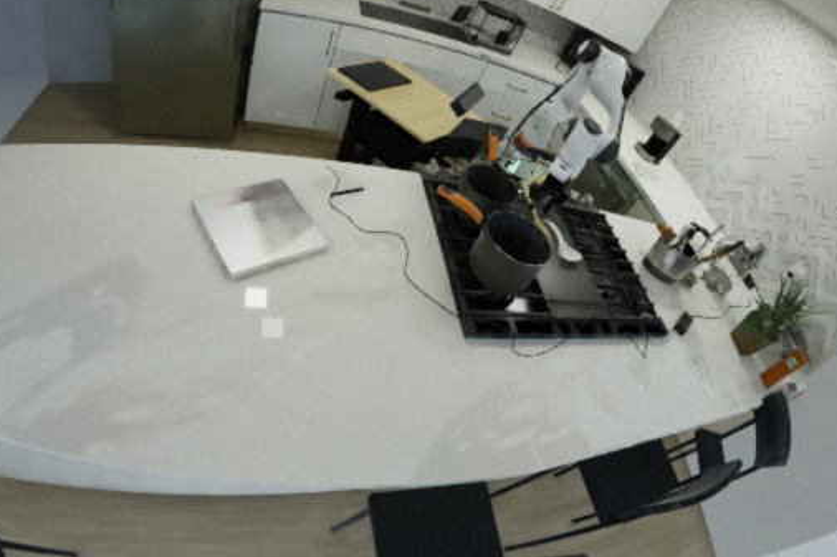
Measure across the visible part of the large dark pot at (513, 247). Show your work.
Actual size ≈ 32.2 cm
Edges: (440, 185), (534, 278)
Apparent size = √((534 − 440)² + (278 − 185)²) = 132 px
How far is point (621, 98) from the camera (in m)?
1.239
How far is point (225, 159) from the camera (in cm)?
108.0
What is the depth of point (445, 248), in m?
1.160
